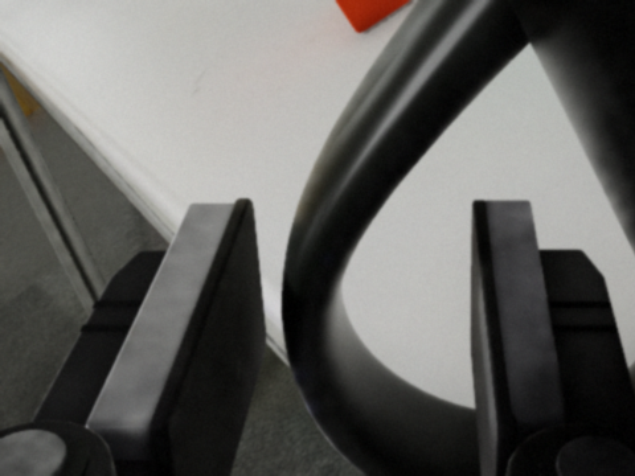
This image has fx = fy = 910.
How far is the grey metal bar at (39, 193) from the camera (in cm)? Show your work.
True span ~ 4.6 cm
Edge pixels: (29, 198), (58, 184)
Apparent span = sqrt((58 - 29)**2 + (198 - 184)**2) = 32 px
Depth = focal length * true span / apparent span = 910 * 4.6 / 32 = 130.8 cm
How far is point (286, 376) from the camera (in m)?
1.792
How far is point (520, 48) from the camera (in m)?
0.074
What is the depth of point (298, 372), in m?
0.095
